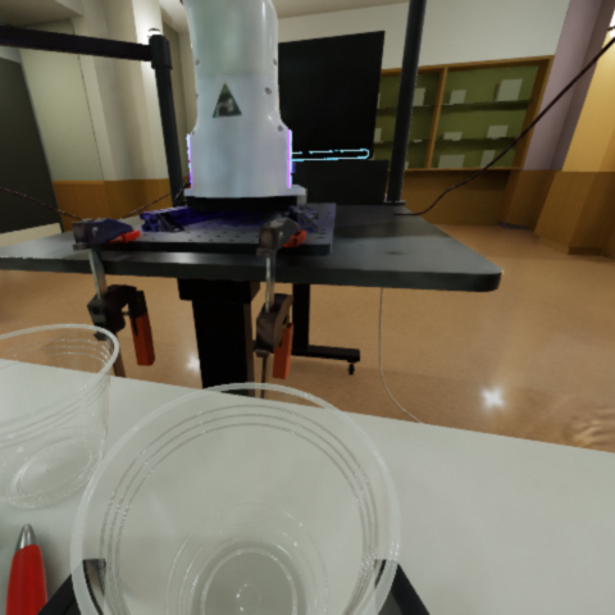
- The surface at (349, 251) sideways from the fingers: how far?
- 4.1 inches right
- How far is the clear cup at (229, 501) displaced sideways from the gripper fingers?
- 0.3 inches left
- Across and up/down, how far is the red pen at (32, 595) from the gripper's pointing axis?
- 3.3 inches left, 0.8 inches down
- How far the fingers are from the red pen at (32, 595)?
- 3.4 inches
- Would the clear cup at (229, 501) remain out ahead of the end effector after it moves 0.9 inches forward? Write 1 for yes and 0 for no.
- 1
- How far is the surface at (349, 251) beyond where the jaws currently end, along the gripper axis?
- 8.8 inches
